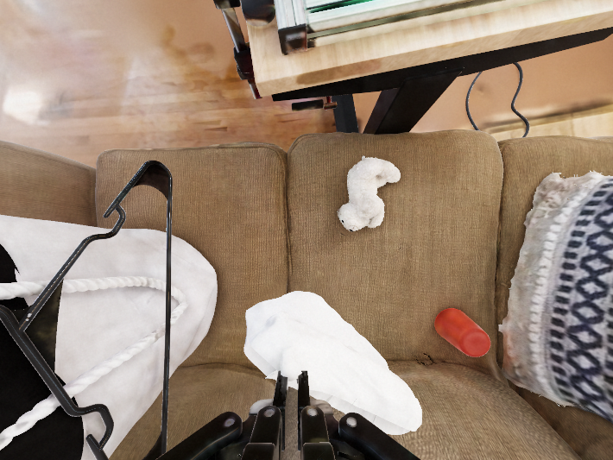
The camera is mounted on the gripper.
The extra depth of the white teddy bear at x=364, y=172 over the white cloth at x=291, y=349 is 31cm.
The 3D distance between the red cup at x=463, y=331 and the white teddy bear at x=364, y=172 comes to 39cm.
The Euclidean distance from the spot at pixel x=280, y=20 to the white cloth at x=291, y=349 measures 38cm.
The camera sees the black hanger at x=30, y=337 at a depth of 18cm.
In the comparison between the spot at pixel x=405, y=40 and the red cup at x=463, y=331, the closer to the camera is the spot at pixel x=405, y=40.
